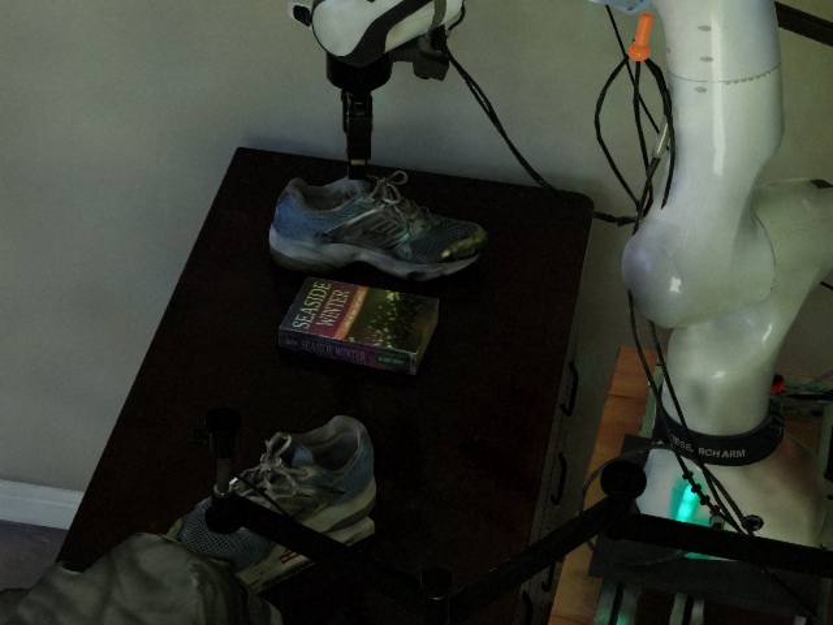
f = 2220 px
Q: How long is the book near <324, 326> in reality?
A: It measures roughly 0.17 meters.
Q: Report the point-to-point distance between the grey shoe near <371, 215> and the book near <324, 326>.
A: Close to 0.17 meters.
